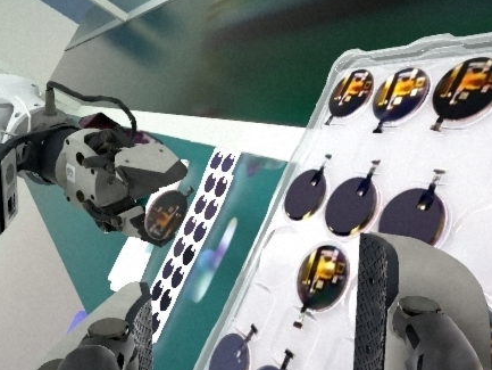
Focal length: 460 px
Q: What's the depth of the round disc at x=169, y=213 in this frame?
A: Around 394 millimeters.
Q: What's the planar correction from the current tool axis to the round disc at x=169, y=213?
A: Left: 58 millimeters and down: 40 millimeters.
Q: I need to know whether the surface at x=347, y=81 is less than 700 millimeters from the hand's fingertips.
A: Yes.
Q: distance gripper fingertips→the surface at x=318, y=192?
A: Around 213 millimeters.
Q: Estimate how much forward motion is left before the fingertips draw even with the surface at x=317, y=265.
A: Around 166 millimeters.
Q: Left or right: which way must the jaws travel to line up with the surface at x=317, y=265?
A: Right.
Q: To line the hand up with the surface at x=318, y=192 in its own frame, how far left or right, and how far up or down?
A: Right: 60 millimeters and down: 13 millimeters.
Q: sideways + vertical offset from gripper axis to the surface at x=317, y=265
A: Right: 54 millimeters and down: 56 millimeters.
